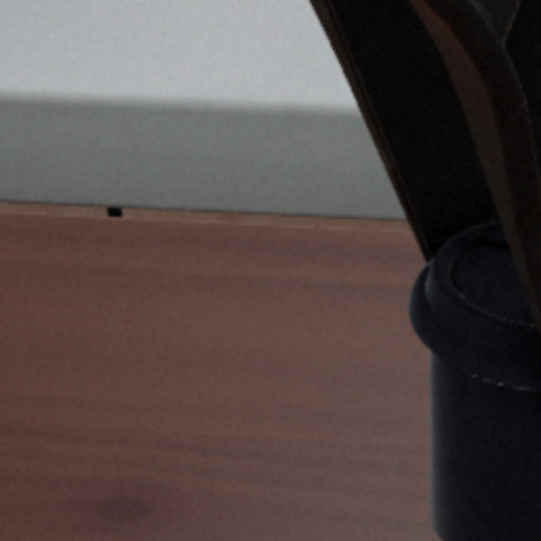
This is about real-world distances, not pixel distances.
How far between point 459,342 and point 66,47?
24.9cm

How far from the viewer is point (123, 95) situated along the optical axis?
0.70 meters

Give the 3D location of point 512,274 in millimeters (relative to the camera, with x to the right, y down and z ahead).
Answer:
(33, 1, 493)

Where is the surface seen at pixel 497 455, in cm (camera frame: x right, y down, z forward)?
(3.1, 2.5, 49.0)

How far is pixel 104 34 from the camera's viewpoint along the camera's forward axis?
0.72m

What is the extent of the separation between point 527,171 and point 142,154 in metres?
0.27

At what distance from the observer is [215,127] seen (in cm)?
69.8

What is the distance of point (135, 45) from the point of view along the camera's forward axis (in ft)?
2.34

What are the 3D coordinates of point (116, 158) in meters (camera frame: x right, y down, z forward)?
(-0.030, -0.022, 0.706)

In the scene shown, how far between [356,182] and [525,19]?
266 millimetres

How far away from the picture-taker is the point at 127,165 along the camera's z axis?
27.81 inches

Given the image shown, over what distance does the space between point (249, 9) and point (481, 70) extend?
0.30m

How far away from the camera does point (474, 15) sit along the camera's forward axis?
0.41m

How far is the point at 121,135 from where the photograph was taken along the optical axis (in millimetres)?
703

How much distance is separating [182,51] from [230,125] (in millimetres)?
23

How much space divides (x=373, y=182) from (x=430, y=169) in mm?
203

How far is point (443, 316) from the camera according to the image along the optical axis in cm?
48.5

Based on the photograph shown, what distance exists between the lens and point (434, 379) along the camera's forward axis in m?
0.49
